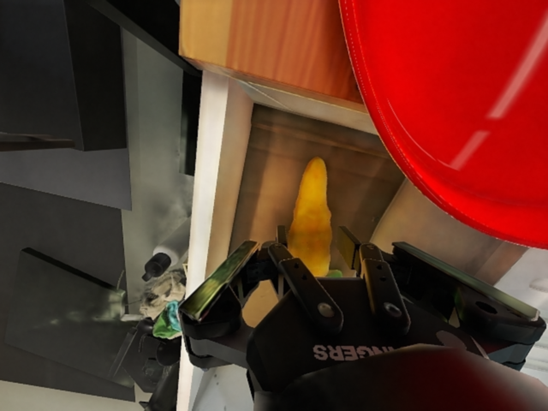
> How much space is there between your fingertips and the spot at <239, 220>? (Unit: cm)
approx. 7.0cm
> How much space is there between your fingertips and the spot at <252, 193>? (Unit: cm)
approx. 6.6cm
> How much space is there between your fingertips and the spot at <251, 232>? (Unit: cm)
approx. 5.9cm
